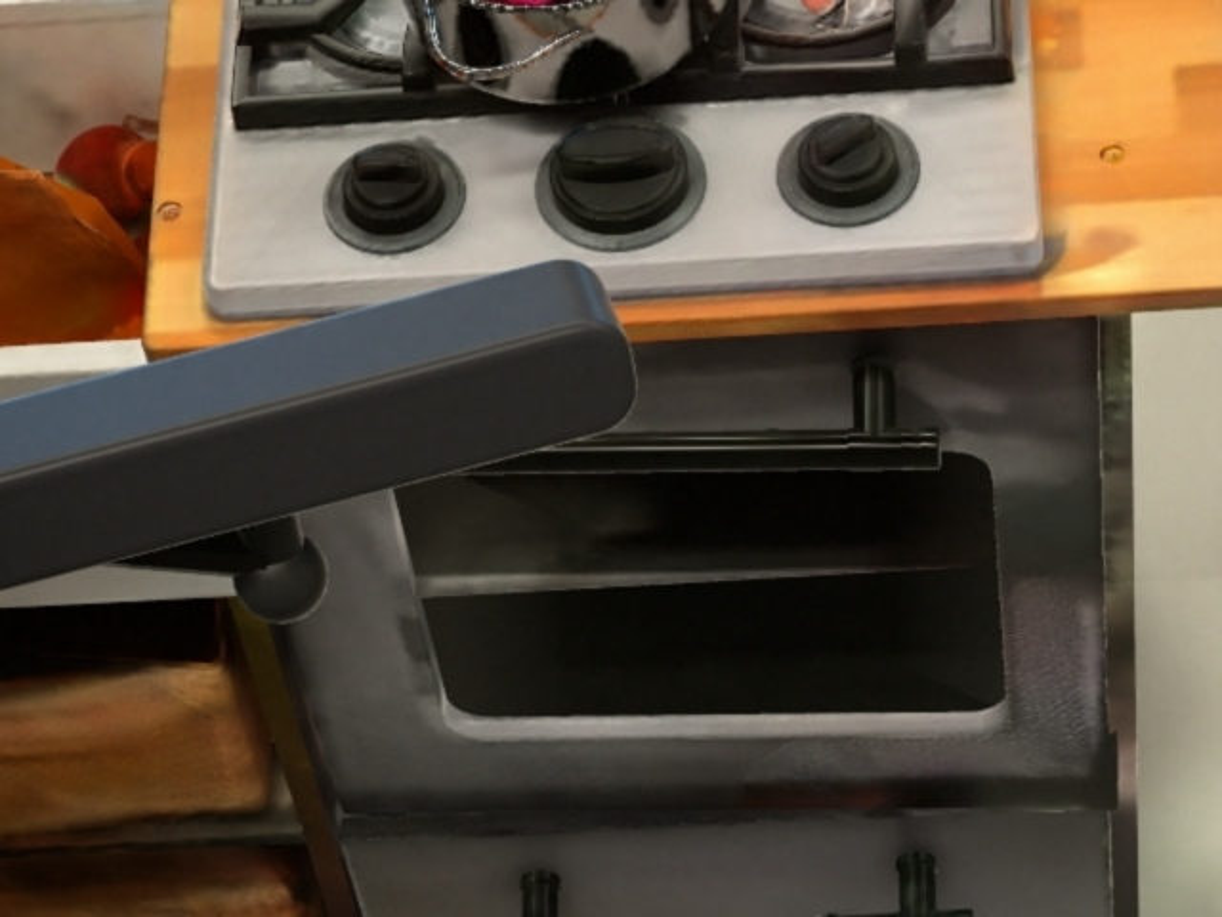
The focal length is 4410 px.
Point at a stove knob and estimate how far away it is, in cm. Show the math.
Position in the image: (611, 195)
Endpoints: (548, 174), (689, 174)
Size in the image = 689 - 548 = 141 px
Real size ≈ 4.9 cm
Depth = focal length · real size / size in the image = 4410 · 4.9 / 141 = 153.3 cm
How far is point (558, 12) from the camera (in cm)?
148.1
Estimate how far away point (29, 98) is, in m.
1.688
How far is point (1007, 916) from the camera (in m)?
1.895
